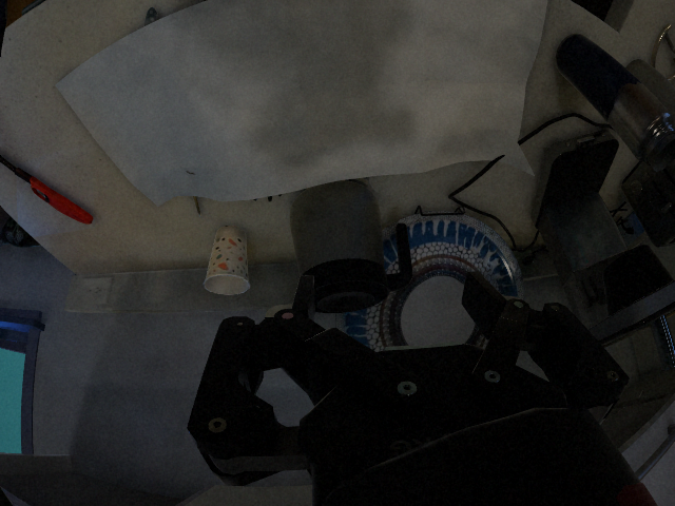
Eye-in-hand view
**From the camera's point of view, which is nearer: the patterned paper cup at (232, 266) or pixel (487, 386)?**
pixel (487, 386)

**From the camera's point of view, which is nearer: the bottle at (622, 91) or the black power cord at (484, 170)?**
the bottle

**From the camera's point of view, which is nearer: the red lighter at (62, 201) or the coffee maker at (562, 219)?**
the red lighter

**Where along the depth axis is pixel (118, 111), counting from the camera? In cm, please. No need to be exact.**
28 cm

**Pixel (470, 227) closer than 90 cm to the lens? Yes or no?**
yes

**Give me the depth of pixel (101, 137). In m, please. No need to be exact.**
0.29 m

